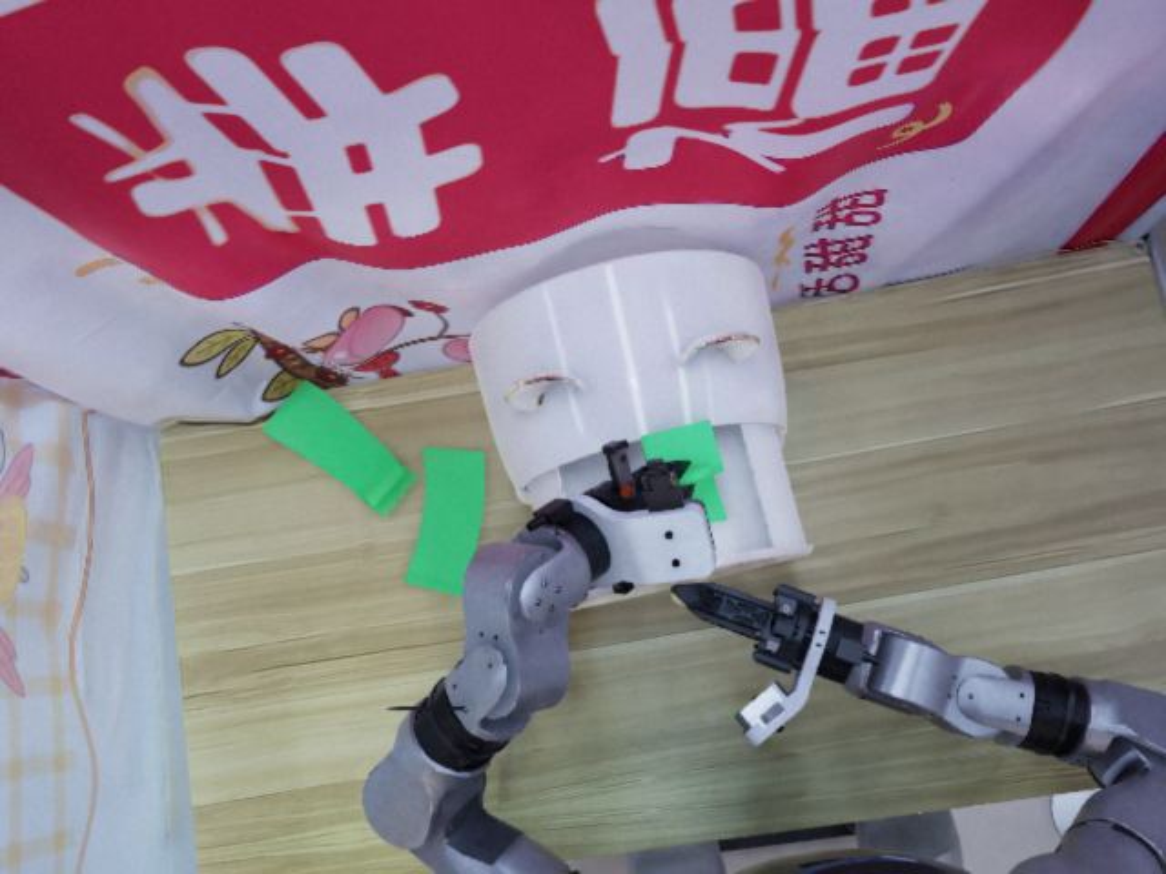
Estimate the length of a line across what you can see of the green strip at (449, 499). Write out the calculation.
Actual span ~ 14.0 cm
Opposite edges: (437, 591), (457, 449)
Span in pixels = sqrt((457 - 437)**2 + (591 - 449)**2) = 143 px
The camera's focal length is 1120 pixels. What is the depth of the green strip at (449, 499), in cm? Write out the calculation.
Distance from the camera = focal length * actual span / span in pixels = 1120 * 14.0 / 143 = 109.7 cm
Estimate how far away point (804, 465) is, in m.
1.083
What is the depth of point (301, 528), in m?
1.116
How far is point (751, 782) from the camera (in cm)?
103.2
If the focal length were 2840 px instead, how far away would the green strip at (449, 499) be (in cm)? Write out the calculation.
Distance from the camera = focal length * actual span / span in pixels = 2840 * 14.0 / 143 = 278.0 cm
